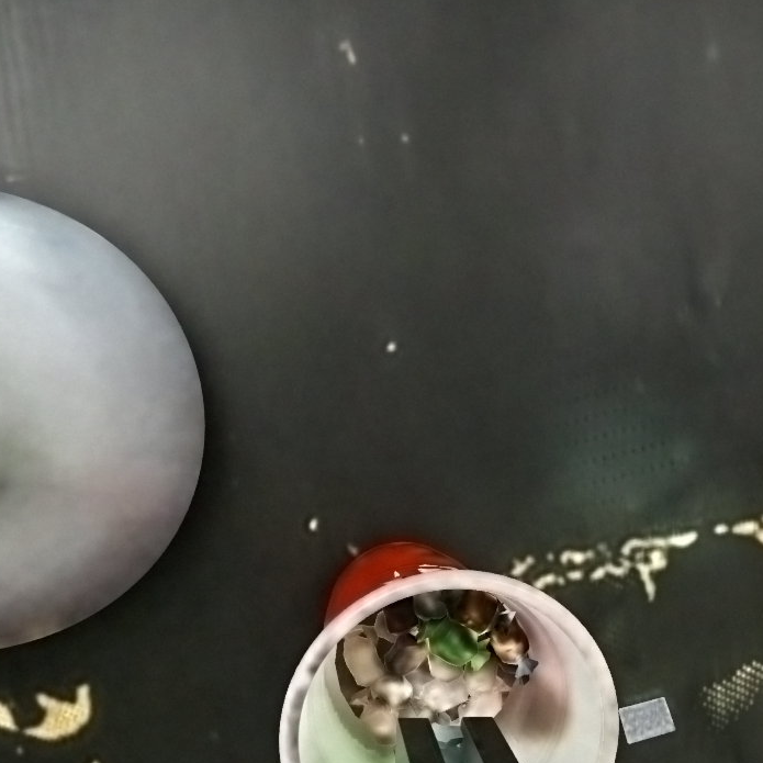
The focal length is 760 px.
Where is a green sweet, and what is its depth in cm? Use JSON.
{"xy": [457, 638], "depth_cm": 20.1}
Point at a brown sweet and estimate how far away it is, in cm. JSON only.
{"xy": [481, 614], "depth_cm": 20.1}
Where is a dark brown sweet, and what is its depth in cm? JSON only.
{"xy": [404, 614], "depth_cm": 20.2}
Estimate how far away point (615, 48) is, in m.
0.26
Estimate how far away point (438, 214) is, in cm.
25.9
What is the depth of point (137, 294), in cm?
21.2
